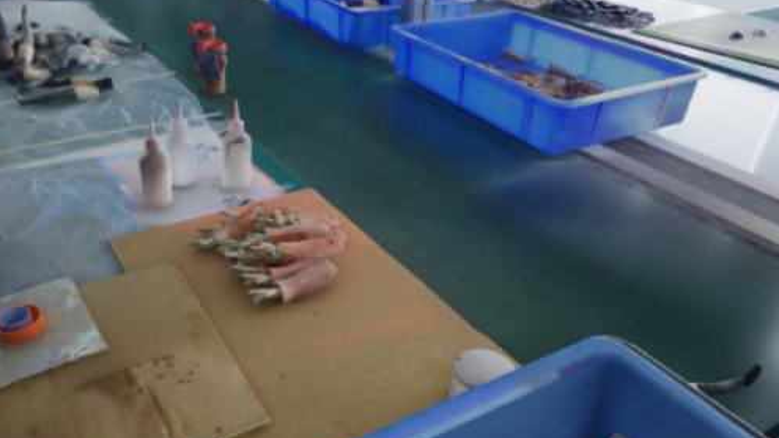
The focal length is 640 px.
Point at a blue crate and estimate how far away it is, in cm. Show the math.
Pixel: (436, 66)
Edges: (395, 37), (671, 125)
Size in the image = sqrt((671 - 395)**2 + (125 - 37)**2) = 290 px
Physical size ~ 45.5 cm
Depth = focal length * physical size / size in the image = 640 * 45.5 / 290 = 100.4 cm
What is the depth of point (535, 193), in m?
0.78
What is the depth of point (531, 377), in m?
0.38
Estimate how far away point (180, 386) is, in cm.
47.7
